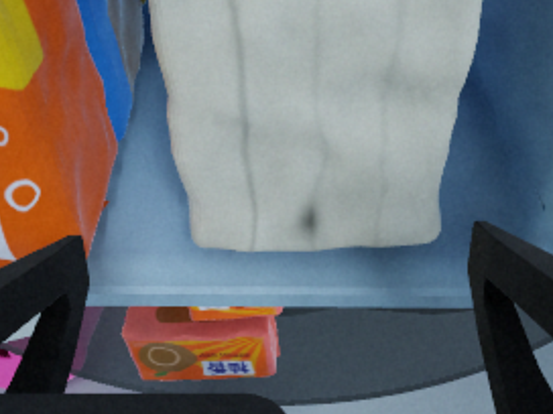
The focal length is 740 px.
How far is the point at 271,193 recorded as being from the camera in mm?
238

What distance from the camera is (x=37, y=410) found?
0.09 metres

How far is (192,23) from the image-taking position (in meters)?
0.19

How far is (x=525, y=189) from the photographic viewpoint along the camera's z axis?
0.26m

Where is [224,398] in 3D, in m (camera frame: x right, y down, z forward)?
(-0.006, 0.023, 0.091)

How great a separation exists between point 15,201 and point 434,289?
14.4 cm

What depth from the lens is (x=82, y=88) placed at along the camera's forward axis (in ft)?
0.80

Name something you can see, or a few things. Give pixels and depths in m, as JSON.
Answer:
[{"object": "greyish white block", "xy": [364, 33], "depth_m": 0.191}]

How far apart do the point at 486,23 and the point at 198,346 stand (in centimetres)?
34.1

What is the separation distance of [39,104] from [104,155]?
0.06 meters

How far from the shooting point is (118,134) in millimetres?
296

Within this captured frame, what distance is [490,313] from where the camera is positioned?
156 mm

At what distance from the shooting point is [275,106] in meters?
0.21

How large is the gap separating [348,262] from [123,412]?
18.9 cm

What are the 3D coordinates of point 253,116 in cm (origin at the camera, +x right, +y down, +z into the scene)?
(-0.7, -2.6, 21.3)
